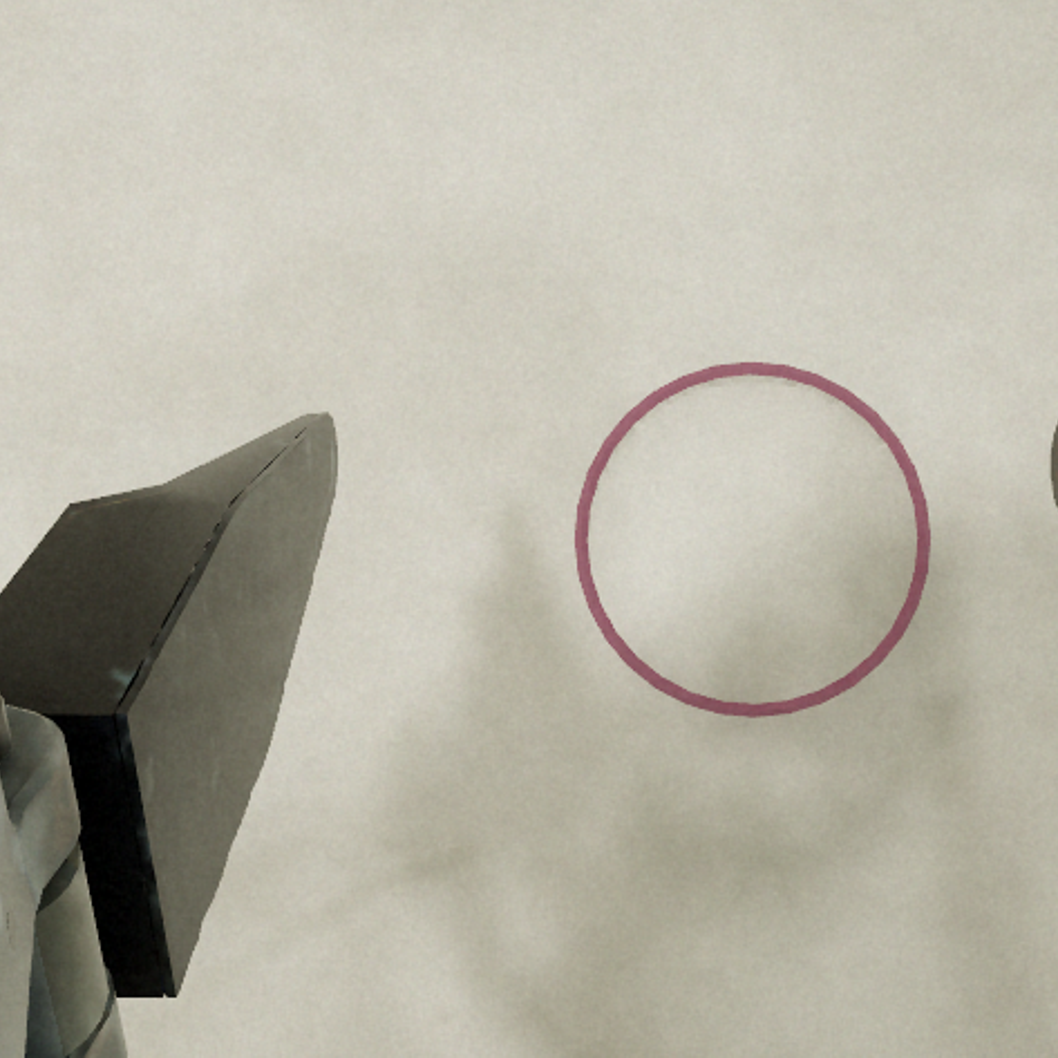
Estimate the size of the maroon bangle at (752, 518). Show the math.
Real span ≈ 4.8 cm
Endpoints: (752, 362), (752, 717)
Span in the image = 717 − 362 = 355 px
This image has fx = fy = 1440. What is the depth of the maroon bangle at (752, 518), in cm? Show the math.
Depth = focal length × real span ÷ span in the image = 1440 × 4.8 ÷ 355 = 19.5 cm
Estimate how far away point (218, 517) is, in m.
0.098
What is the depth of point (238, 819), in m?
0.100
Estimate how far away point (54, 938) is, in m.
0.072
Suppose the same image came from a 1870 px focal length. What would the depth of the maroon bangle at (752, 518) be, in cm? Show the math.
Depth = focal length × real span ÷ span in the image = 1870 × 4.8 ÷ 355 = 25.3 cm
